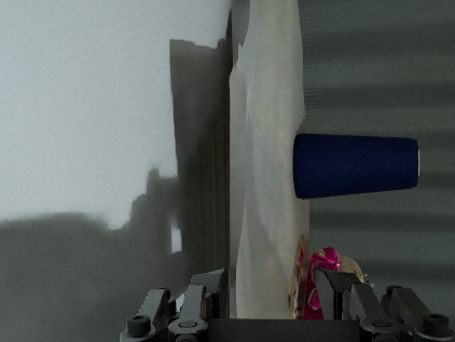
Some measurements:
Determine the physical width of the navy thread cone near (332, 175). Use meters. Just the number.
0.050
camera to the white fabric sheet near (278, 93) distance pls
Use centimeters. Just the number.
39.9
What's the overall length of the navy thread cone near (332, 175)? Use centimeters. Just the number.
10.4
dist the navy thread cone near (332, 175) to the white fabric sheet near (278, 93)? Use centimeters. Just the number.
8.3
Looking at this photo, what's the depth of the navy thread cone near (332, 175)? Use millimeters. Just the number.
404
